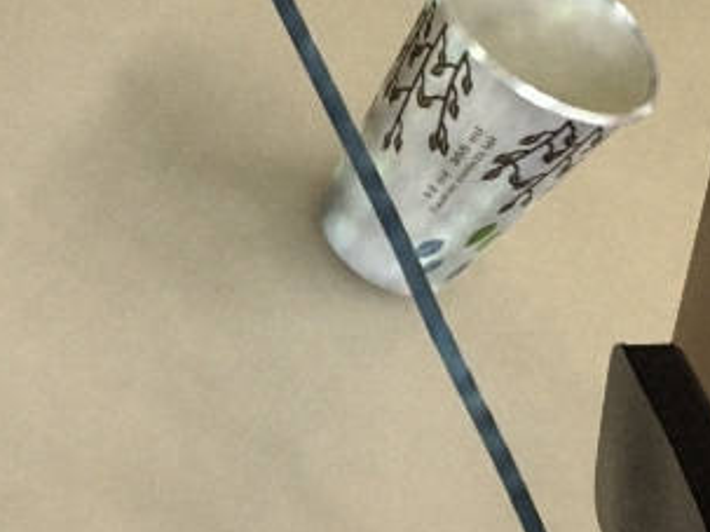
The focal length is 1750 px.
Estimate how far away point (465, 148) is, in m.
0.590
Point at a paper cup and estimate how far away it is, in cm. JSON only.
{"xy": [476, 148], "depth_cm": 58.8}
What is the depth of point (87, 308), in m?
0.581
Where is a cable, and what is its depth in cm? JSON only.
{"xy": [338, 111], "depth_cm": 52.3}
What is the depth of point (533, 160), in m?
0.588
